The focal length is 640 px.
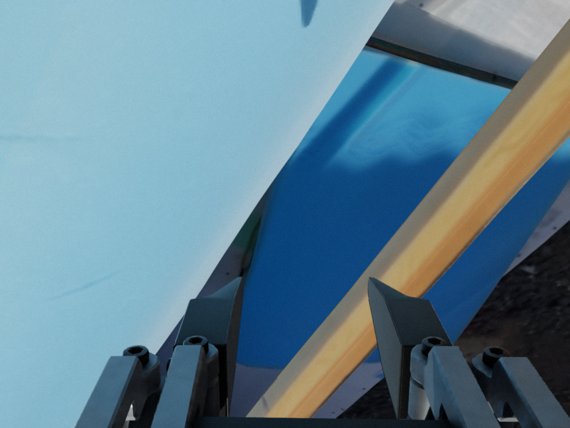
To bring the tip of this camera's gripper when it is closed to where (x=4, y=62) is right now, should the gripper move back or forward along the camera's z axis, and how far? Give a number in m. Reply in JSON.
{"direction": "back", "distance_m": 0.021}

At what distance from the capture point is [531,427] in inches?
4.34

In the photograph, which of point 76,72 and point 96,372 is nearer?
point 76,72

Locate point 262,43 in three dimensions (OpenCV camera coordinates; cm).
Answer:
(-0.8, -5.8, 21.7)

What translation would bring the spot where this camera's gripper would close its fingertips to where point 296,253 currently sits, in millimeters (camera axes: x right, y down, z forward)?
(9, 31, 678)

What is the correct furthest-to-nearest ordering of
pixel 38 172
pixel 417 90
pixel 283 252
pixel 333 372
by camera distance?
1. pixel 283 252
2. pixel 417 90
3. pixel 333 372
4. pixel 38 172

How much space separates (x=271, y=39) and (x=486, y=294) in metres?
0.900

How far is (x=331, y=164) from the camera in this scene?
0.809 meters

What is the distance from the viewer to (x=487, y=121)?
38.8cm

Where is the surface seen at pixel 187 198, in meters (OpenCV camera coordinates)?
(-0.040, -0.006, 0.261)

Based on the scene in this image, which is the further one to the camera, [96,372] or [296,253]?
[296,253]

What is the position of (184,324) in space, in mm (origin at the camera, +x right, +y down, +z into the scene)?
(-25, 28, 160)

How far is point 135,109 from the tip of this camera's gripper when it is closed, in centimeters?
8.2

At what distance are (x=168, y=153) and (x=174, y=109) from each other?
20 millimetres

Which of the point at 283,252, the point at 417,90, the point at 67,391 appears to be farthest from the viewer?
the point at 283,252

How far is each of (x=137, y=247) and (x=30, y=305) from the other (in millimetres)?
51

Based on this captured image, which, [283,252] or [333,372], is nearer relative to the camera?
[333,372]

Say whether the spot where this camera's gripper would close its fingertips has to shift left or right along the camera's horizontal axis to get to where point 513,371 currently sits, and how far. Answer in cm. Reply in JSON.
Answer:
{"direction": "right", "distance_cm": 3.7}

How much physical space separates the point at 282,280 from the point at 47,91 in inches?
28.83

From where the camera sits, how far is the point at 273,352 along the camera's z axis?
1009 millimetres

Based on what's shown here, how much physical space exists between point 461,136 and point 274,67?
24.74 inches

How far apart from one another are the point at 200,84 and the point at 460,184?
0.741 ft

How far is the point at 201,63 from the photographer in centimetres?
21.1

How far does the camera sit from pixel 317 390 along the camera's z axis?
474 millimetres

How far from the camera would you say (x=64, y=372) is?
0.320 metres

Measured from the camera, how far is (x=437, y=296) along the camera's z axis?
3.304 feet

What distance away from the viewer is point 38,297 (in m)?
0.265
